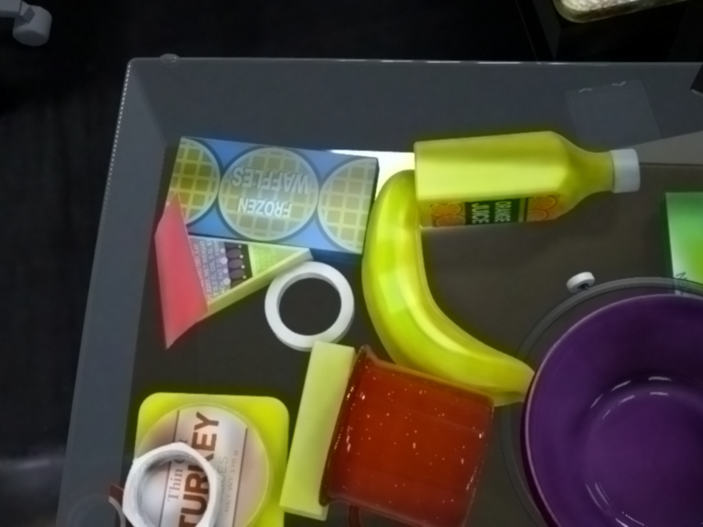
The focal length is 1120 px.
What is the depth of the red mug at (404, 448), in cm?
57.1
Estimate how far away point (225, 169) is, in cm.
74.5
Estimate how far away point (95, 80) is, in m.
1.839
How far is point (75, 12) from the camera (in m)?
1.905
